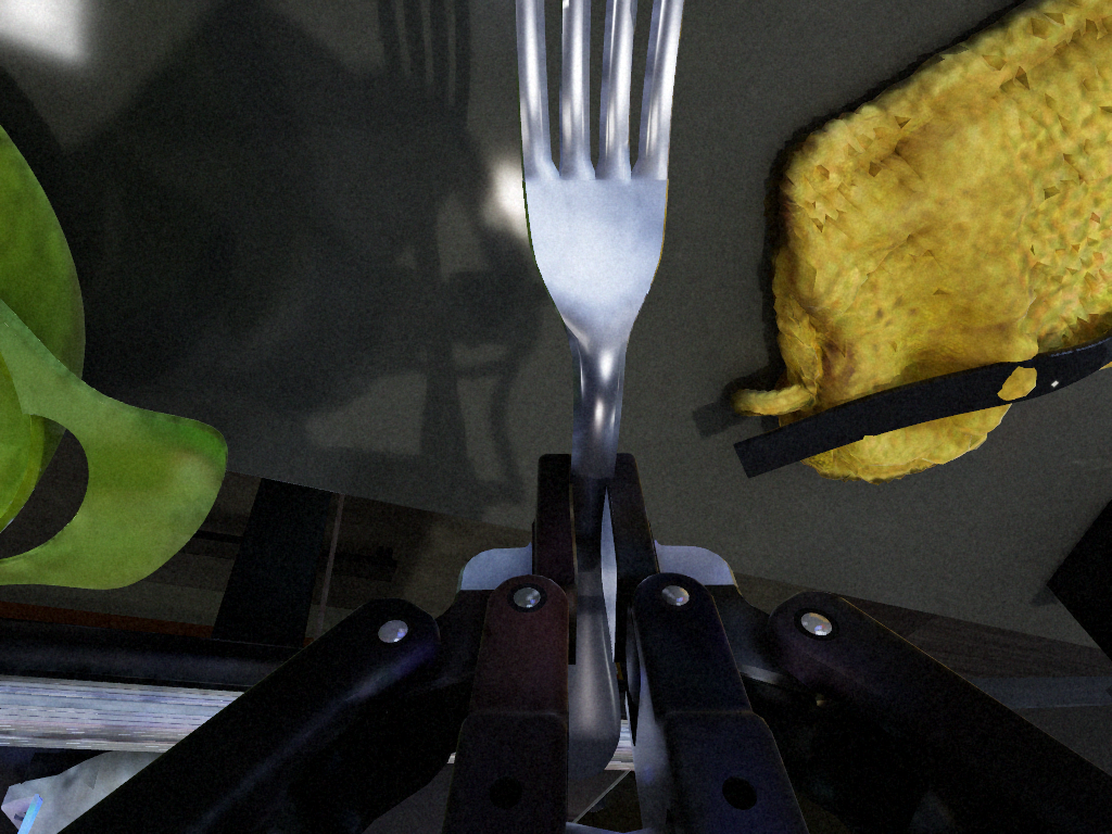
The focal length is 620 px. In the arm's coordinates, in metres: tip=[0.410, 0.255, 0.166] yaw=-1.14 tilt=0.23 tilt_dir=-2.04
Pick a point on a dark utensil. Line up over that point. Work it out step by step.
Dark utensil: at (814, 438)
Spot straight below the gripper: (525, 249)
Offset right in the image ~ 0.114 m
Offset up in the image ~ -0.072 m
Image right, in the arm's axes = (cos(yaw), sin(yaw)) = (cos(-1.14), sin(-1.14)) = (0.418, -0.909)
Image up, in the arm's axes = (-sin(yaw), cos(yaw)) = (0.909, 0.418)
Move = offset right * image right + offset up * image up = 0.114 * (0.418, -0.909) + (-0.072) * (0.909, 0.418) = (-0.018, -0.134) m
Target = tip + move = (0.410, 0.255) + (-0.018, -0.134) = (0.392, 0.121) m
Distance to move = sqrt((-0.018)**2 + (-0.134)**2) = 0.135 m
Lined up already (within 0.02 m)? 0.135 >= 0.02, so no
